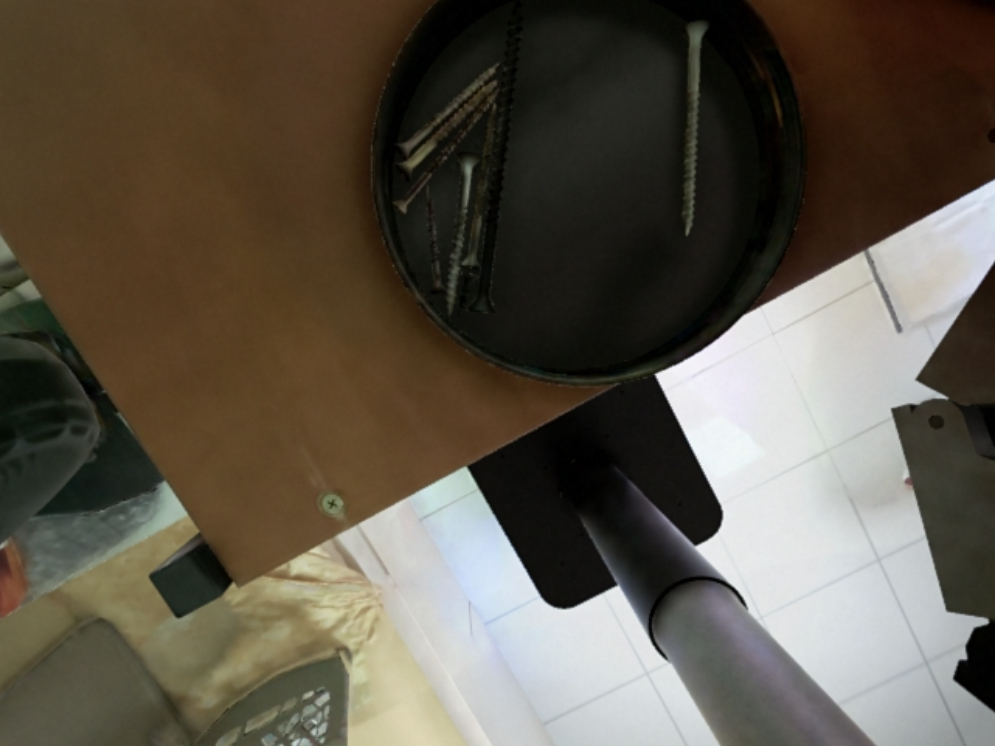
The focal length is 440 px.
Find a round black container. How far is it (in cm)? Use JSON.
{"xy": [612, 287], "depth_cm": 14.1}
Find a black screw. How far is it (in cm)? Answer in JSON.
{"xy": [511, 56], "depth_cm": 12.9}
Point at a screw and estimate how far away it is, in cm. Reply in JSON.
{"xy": [405, 169], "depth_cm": 13.1}
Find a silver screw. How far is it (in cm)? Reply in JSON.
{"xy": [468, 163], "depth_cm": 13.1}
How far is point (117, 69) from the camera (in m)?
0.14
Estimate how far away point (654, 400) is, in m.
1.18
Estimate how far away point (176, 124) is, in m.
0.14
